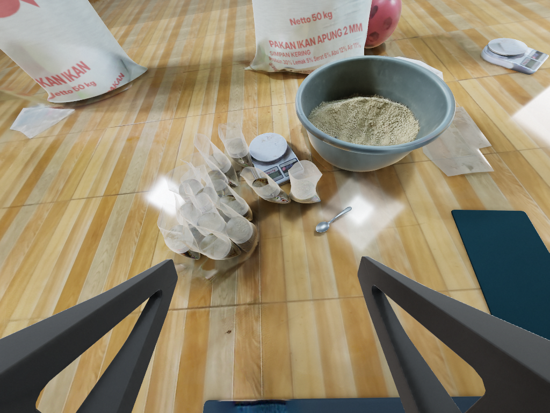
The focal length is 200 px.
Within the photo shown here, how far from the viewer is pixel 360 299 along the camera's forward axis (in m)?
0.482

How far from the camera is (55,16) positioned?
779 millimetres

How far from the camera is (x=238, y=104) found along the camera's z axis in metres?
0.895

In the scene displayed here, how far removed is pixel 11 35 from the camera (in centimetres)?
77.3

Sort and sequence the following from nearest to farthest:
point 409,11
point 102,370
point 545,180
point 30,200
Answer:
point 102,370 → point 545,180 → point 30,200 → point 409,11

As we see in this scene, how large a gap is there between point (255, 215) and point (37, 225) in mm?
782

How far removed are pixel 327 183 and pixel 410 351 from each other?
0.598 metres

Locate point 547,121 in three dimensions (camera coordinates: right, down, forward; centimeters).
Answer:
(93.6, -29.2, 67.1)

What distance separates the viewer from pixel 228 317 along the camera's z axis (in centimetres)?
49.5

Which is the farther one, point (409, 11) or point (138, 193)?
point (409, 11)

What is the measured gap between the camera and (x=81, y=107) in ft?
3.345

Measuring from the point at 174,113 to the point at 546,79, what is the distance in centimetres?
153.5

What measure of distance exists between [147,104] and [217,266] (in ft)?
3.006

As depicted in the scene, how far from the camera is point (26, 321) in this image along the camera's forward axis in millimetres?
541

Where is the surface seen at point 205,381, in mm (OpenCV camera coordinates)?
(-156, 393, 439)

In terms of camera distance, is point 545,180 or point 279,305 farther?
point 545,180

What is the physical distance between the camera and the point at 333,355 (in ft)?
1.433
